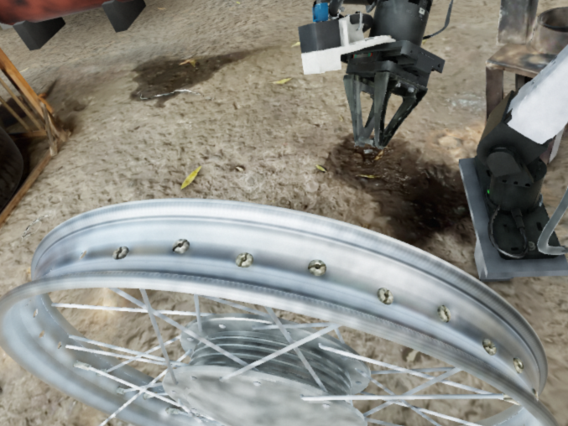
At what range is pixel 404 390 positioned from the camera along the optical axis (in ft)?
1.952

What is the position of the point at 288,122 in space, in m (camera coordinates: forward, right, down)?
(1.143, 0.012, -0.256)

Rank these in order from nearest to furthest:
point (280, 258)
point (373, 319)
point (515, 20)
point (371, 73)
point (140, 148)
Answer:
point (373, 319), point (280, 258), point (371, 73), point (515, 20), point (140, 148)

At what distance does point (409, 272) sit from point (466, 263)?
546mm

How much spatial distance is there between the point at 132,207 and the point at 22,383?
714mm

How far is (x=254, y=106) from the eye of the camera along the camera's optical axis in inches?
48.62

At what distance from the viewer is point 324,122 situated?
3.616 feet

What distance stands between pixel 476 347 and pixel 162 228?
7.73 inches

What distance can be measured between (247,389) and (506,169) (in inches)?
15.43

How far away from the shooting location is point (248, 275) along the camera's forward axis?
0.213 m

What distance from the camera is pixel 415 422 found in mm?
565

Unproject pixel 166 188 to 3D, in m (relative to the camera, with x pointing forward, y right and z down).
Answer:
(1.061, -0.306, -0.064)

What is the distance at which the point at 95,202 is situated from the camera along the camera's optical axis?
1.083 m

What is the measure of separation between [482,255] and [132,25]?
2.018 metres

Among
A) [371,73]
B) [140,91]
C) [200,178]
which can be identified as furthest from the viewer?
[140,91]

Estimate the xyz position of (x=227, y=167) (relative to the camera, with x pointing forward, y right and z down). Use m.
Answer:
(1.070, -0.148, -0.120)

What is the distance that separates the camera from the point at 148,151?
3.931ft

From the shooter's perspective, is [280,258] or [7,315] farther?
[7,315]

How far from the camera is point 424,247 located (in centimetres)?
75.8

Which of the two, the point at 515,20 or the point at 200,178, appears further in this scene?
the point at 200,178

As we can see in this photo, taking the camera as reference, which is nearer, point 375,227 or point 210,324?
point 210,324

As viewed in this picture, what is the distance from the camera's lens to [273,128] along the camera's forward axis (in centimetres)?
113.3

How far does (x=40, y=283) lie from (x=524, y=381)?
1.020 ft
